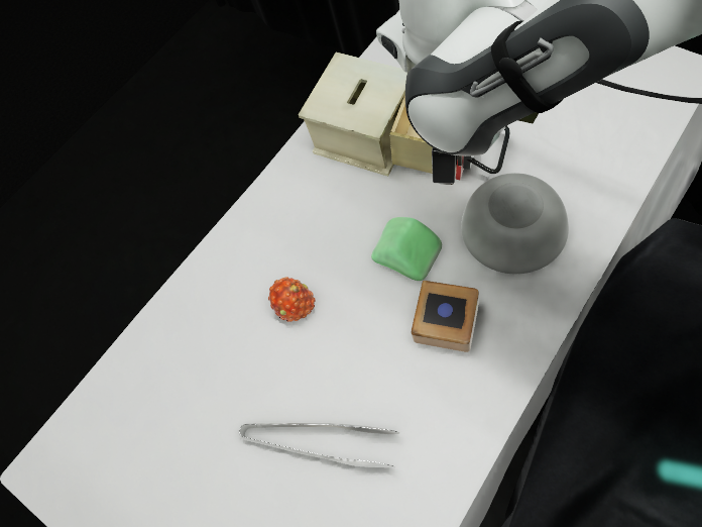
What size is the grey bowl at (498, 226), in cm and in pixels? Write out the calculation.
Actual span ≈ 16.6 cm
Opposite edges: (460, 223), (568, 223)
Apparent span = 568 - 460 = 108 px
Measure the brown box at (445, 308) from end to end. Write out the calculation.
Actual span ≈ 9.3 cm
Opposite edges: (439, 347), (450, 284)
Apparent span = sqrt((450 - 439)^2 + (347 - 284)^2) = 64 px
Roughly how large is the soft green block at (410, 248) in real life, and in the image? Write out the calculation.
Actual span ≈ 9.4 cm
Opposite edges: (382, 234), (434, 260)
Apparent span = sqrt((434 - 382)^2 + (260 - 234)^2) = 58 px
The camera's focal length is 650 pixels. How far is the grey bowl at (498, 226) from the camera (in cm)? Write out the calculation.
Distance from the camera = focal length * actual span / apparent span = 650 * 16.6 / 108 = 99.9 cm
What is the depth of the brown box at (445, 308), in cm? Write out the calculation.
Distance from the camera = focal length * actual span / apparent span = 650 * 9.3 / 64 = 94.5 cm
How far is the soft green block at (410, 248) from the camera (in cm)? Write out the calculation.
Distance from the camera = focal length * actual span / apparent span = 650 * 9.4 / 58 = 105.3 cm
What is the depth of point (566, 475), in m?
0.807
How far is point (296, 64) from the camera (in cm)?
228.8
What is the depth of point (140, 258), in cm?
198.4
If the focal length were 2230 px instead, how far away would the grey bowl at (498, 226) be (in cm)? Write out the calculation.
Distance from the camera = focal length * actual span / apparent span = 2230 * 16.6 / 108 = 342.8 cm
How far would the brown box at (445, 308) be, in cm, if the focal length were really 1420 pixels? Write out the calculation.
Distance from the camera = focal length * actual span / apparent span = 1420 * 9.3 / 64 = 206.3 cm
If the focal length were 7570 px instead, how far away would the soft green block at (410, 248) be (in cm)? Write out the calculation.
Distance from the camera = focal length * actual span / apparent span = 7570 * 9.4 / 58 = 1226.9 cm
